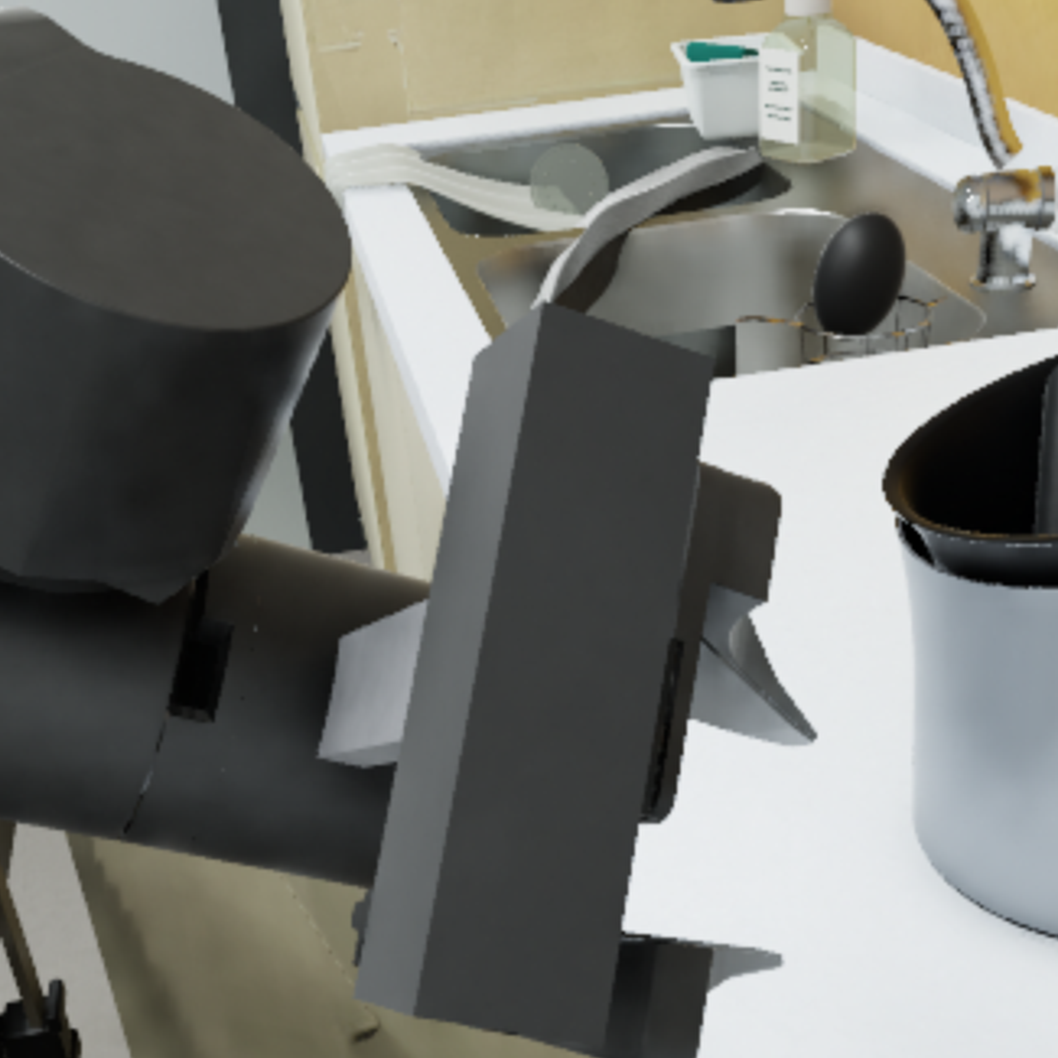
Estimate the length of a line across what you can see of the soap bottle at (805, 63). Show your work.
Real size ~ 9.3 cm
Endpoints: (759, 63), (856, 63)
Apparent size = 856 - 759 = 97 px
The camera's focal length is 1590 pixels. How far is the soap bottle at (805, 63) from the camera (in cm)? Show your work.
Depth = focal length * real size / apparent size = 1590 * 9.3 / 97 = 152.4 cm
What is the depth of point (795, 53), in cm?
151.7
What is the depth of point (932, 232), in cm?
133.9
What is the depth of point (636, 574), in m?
0.20
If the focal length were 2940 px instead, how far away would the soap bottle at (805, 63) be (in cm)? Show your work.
Depth = focal length * real size / apparent size = 2940 * 9.3 / 97 = 281.9 cm
